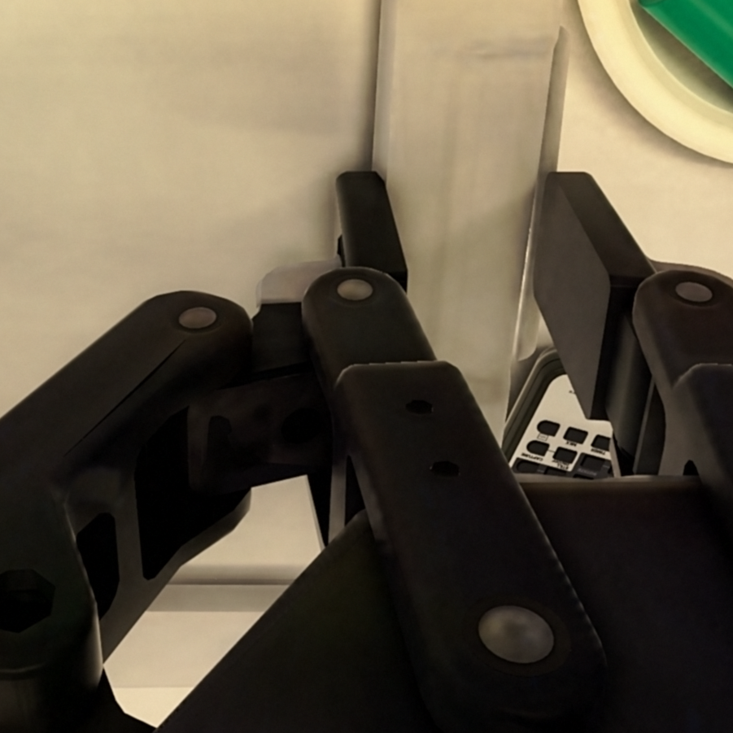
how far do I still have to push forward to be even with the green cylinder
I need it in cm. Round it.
about 14 centimetres

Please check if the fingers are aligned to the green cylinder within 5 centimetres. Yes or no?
no

